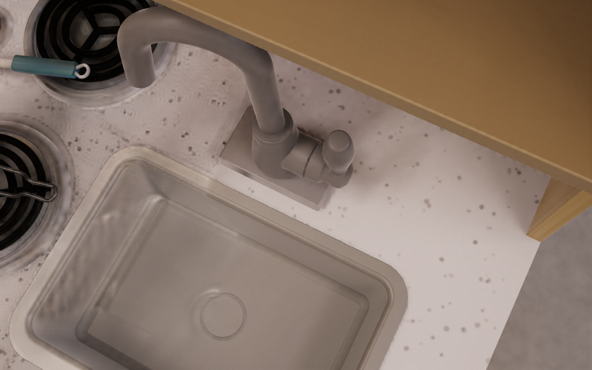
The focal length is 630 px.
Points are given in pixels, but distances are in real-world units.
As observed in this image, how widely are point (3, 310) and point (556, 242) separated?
893 mm

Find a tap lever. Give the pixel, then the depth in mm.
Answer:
(335, 154), 408 mm

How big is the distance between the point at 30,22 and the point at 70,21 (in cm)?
3.8

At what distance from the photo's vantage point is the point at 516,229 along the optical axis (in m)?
0.483

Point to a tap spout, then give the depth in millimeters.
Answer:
(174, 29), 327 millimeters

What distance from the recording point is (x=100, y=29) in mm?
547

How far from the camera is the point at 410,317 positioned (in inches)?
18.43

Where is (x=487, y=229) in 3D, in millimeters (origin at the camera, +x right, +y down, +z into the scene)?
(146, 34, 484)

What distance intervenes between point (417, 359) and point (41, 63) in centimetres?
38.1

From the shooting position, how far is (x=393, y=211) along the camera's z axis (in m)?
0.493

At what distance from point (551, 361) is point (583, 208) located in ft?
2.383

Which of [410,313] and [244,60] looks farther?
[410,313]

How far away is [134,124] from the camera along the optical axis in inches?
20.92

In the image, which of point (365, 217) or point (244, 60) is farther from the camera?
point (365, 217)

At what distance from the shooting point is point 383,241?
487 millimetres

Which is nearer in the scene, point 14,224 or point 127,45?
point 127,45

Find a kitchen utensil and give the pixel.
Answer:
(71, 71)

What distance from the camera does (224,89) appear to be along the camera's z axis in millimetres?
535

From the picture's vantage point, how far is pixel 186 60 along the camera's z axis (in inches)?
21.51

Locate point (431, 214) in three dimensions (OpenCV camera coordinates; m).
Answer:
(0.105, 0.023, 0.491)
